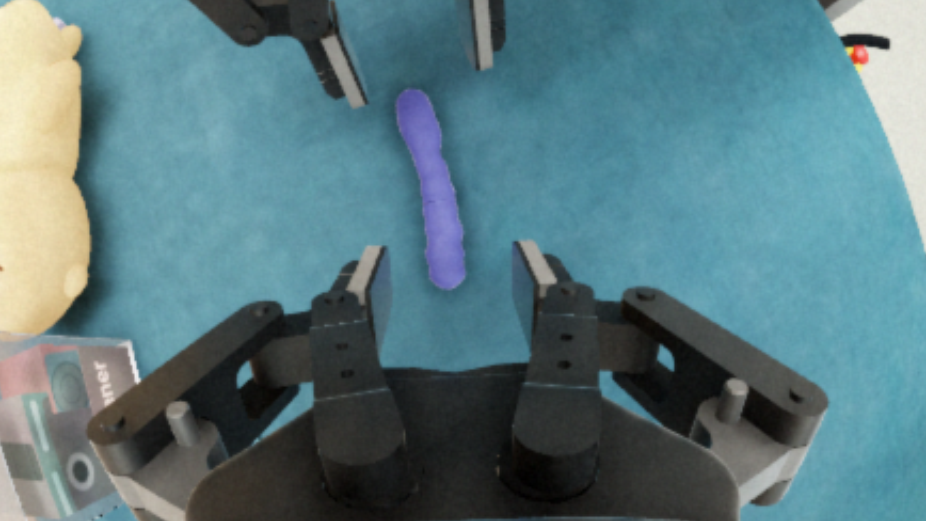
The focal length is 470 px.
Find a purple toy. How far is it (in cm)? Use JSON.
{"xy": [410, 114], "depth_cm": 21.8}
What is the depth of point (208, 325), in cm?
21.6
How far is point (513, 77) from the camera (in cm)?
23.9
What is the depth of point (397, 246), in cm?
22.6
